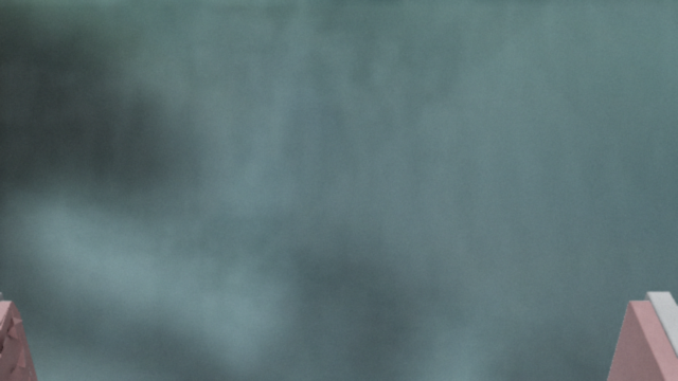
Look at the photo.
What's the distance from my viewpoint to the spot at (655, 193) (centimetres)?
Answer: 80
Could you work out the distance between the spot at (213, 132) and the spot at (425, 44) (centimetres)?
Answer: 24
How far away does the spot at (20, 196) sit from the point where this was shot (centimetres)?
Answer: 80
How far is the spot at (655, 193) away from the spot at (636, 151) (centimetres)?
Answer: 5
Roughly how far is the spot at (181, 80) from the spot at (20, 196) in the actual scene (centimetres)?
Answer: 20
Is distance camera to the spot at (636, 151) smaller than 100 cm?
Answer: yes
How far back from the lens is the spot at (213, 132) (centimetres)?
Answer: 82
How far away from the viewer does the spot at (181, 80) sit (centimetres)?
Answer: 83
